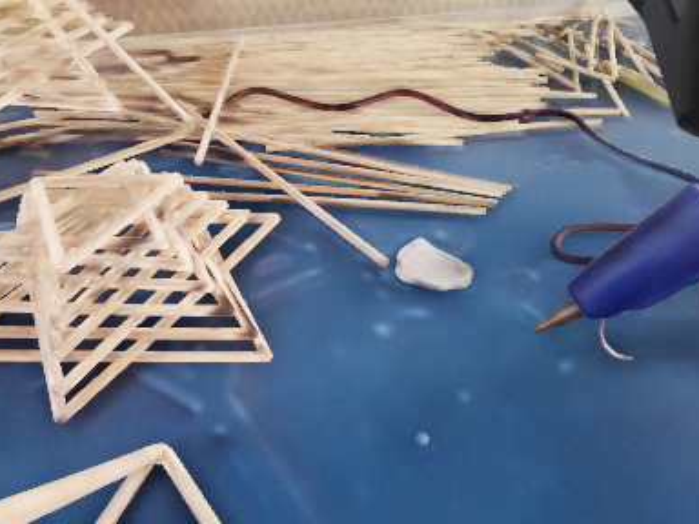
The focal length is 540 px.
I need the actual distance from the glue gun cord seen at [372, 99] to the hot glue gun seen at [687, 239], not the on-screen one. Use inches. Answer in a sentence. They're about 8.6 inches apart.
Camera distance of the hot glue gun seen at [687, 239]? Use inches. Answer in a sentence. I'd say 7.2 inches.
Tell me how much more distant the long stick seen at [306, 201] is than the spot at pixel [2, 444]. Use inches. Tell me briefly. 3.5 inches farther.
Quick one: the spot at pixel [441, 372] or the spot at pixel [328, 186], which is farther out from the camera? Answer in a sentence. My answer is the spot at pixel [328, 186].
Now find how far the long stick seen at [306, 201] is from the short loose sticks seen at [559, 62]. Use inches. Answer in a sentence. I get 9.7 inches.
